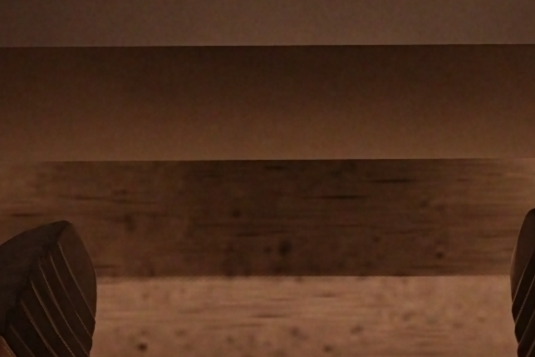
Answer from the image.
Prompt: How far from the tips of my gripper is pixel (118, 294)?
Response: ~30.7 centimeters

Prompt: Looking down the gripper's axis, how far ahead of the tips is pixel (466, 339)?
Response: ~13.5 centimeters

Prompt: Must the jaws be moved left so they line up with pixel (466, 339)?
Response: No

Prompt: End effector frame, image vertical: up or down toward pixel (466, 339)?
Response: Down

